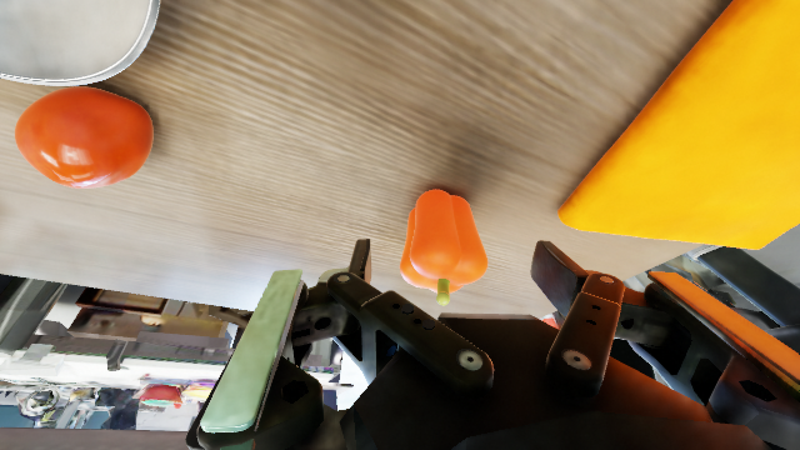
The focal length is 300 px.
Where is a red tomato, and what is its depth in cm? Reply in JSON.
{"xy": [73, 151], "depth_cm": 12.3}
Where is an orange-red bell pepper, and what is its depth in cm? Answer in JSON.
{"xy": [443, 241], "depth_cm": 15.6}
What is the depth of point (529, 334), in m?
0.090
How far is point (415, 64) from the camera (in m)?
0.132
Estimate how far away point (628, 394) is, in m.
0.071
